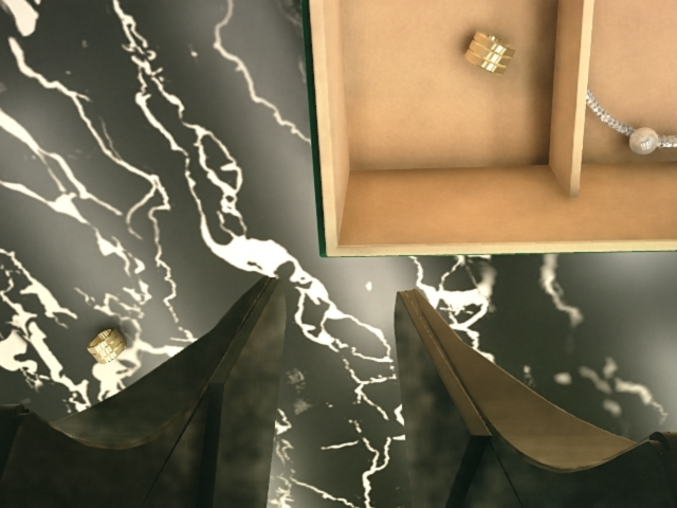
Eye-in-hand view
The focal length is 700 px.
| real distance the surface at 615,304 to the silver bracelet at pixel 646,143 | 0.07 m |
| the surface at 96,423 depth | 0.08 m |
| the silver bracelet at pixel 646,143 camera depth | 0.22 m |
